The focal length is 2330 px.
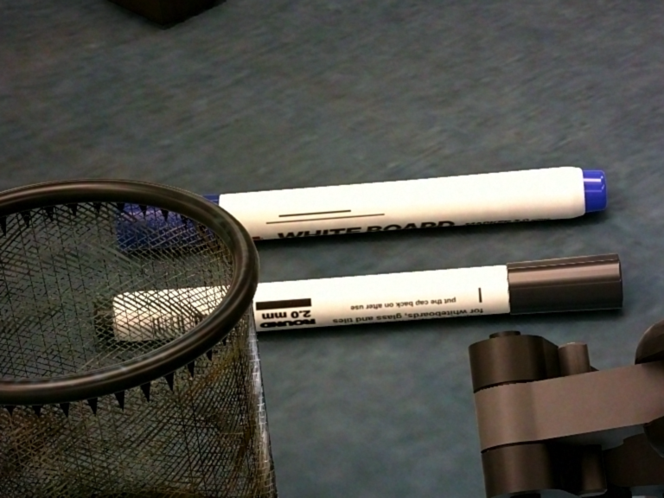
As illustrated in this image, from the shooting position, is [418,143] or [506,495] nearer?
[506,495]

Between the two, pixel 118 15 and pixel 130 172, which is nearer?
pixel 130 172

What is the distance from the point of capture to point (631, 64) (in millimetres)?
792

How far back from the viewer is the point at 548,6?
0.835 meters

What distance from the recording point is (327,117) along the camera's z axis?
30.76 inches

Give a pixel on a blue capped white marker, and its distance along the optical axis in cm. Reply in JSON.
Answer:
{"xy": [579, 195], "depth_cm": 70.3}

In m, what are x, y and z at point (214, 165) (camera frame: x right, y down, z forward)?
(-0.038, -0.027, 0.761)

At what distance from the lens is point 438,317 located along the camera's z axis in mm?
669

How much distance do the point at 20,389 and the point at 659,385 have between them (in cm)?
17.7

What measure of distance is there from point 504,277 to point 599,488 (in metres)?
0.301

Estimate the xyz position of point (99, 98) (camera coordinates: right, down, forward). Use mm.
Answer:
(-80, -52, 808)

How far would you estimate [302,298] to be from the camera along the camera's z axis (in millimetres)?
666

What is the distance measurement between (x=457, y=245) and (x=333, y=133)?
8.4 centimetres

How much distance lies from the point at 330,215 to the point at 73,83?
0.152m

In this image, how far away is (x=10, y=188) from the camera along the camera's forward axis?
0.761m

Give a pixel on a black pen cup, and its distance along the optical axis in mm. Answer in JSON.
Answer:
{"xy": [233, 304], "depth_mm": 504}

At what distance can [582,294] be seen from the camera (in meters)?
0.661

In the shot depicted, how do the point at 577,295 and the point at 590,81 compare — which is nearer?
the point at 577,295

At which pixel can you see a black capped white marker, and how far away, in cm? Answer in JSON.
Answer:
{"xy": [431, 303], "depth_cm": 66.4}

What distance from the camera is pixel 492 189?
0.704 meters
